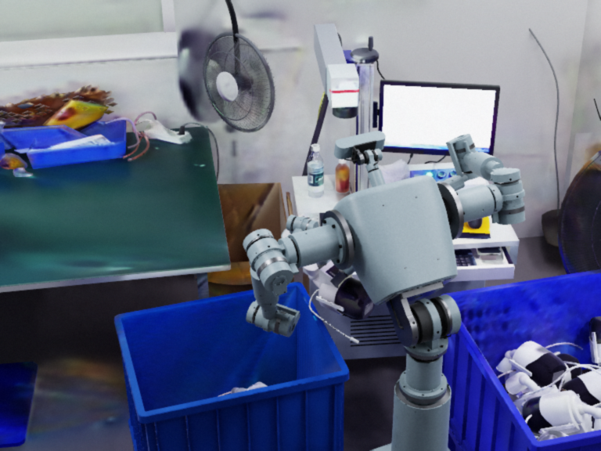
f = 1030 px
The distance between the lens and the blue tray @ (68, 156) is 4.36 m.
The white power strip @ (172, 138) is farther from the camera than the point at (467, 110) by 0.70 m.
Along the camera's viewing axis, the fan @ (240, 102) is 4.28 m out.
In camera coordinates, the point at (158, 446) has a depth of 3.26 m.
